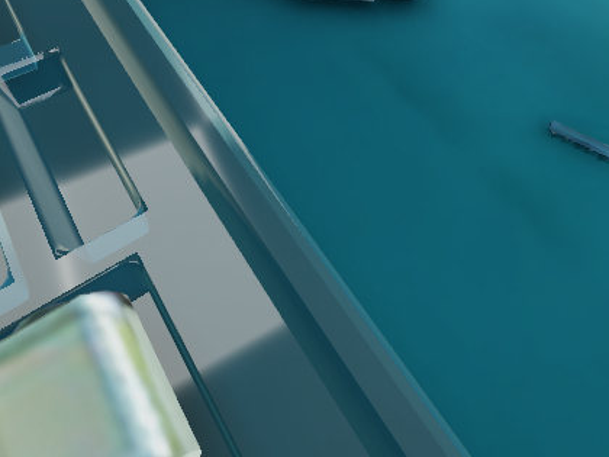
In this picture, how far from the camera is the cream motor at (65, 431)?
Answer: 0.068 m
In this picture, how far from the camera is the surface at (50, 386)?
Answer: 0.070 m
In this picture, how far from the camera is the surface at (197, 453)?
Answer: 0.073 m
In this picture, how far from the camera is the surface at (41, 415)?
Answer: 0.069 m
